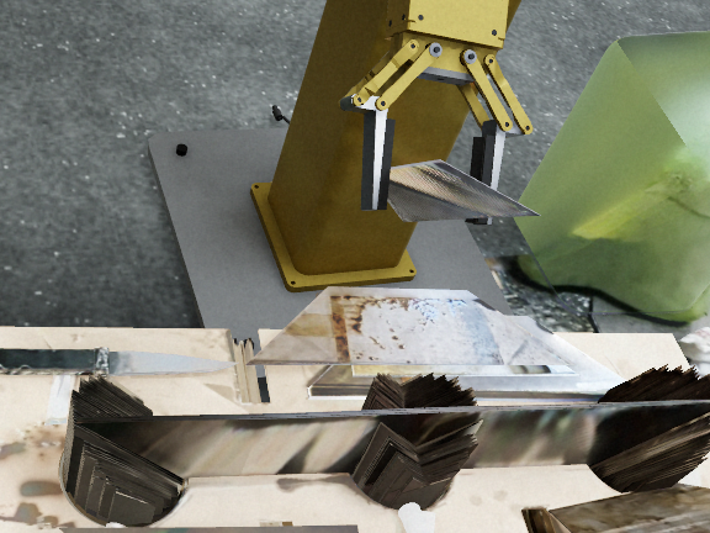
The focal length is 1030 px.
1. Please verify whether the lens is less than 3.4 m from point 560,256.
yep
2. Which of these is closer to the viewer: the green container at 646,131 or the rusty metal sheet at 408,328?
the rusty metal sheet
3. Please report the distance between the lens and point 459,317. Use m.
around 0.92 m
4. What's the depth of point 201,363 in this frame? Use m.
around 0.81 m
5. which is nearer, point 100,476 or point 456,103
point 100,476
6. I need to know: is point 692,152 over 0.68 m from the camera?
yep
